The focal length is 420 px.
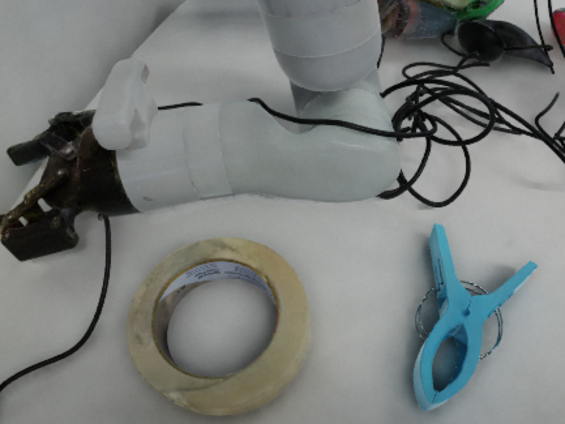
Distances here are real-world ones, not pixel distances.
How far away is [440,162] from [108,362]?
0.302m

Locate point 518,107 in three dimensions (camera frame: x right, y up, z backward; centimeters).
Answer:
(24.2, 11.0, -37.1)

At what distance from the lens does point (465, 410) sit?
214 mm

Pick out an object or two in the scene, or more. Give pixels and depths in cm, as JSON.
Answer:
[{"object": "beige tape roll", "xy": [231, 392], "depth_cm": 21.5}, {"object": "blue plastic clamp", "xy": [453, 311], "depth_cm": 23.1}]

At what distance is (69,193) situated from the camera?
291 mm

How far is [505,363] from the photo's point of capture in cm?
22.7

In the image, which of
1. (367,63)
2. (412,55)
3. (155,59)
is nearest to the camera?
(367,63)

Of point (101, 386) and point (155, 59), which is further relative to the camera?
point (155, 59)

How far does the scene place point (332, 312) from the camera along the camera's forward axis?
0.866 feet

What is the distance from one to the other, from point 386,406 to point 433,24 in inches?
15.96

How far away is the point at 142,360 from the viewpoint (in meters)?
0.231

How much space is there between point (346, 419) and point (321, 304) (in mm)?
78

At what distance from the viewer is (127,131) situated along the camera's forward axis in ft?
0.793

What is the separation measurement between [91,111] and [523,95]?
1.430ft

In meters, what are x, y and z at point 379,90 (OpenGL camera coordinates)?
(0.076, 0.096, -0.313)

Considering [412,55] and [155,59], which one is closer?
[412,55]

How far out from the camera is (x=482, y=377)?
0.224 metres

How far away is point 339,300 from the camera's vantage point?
0.268m
